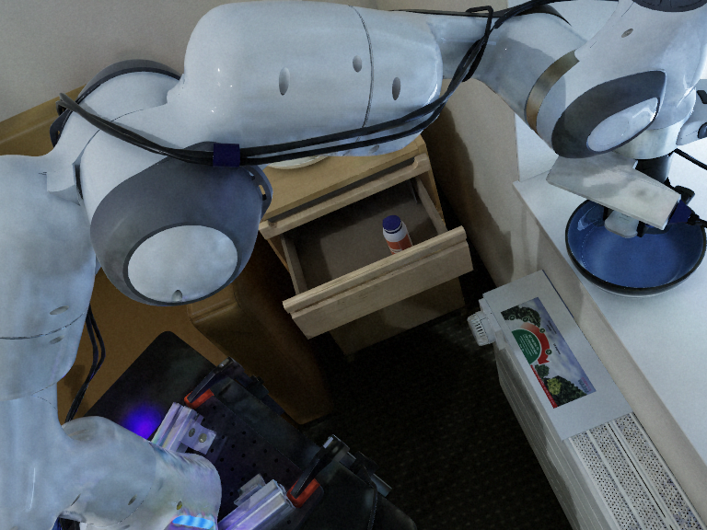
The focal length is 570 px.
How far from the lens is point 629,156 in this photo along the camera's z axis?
61.3cm

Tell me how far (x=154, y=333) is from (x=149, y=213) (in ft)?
3.89

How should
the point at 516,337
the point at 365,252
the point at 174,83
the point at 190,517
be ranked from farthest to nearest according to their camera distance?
1. the point at 365,252
2. the point at 516,337
3. the point at 190,517
4. the point at 174,83

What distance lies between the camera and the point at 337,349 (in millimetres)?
1815

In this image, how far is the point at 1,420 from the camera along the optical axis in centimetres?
51.0

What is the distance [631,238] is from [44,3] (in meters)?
1.49

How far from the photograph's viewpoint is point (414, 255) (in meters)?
1.11

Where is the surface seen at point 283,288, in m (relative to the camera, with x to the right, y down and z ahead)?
(-0.195, 0.066, 1.612)

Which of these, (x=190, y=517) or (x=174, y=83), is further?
(x=190, y=517)

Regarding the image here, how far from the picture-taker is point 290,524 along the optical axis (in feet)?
2.63

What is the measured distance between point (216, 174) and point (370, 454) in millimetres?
1374

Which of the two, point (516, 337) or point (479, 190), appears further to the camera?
point (479, 190)

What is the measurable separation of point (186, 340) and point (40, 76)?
2.835 feet

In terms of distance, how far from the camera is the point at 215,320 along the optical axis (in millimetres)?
1154

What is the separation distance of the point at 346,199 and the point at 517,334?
446 millimetres

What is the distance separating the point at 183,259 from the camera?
353mm

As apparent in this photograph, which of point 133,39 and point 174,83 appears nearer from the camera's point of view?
point 174,83

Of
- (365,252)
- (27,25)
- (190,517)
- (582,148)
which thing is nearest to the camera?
(582,148)

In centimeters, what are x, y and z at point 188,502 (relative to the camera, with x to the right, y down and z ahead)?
(-21.2, 30.6, 73.9)

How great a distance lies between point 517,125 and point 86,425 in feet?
2.41

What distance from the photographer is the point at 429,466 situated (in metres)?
1.53

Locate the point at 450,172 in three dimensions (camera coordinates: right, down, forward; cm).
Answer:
(27.8, -26.4, 162.5)

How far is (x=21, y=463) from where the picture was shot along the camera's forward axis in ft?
1.62
